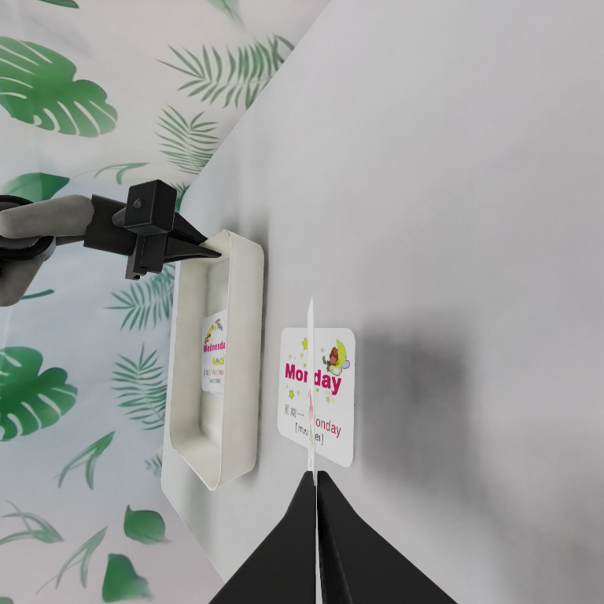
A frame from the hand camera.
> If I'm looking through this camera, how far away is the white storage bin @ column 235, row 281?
31.2 centimeters
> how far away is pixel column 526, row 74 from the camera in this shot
15.3 centimeters
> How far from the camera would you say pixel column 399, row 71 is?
21.7 centimeters
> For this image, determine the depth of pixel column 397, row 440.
19.1 centimeters
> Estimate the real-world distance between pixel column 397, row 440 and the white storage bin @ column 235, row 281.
20.4 centimeters
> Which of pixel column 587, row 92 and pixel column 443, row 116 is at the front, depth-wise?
Pixel column 587, row 92
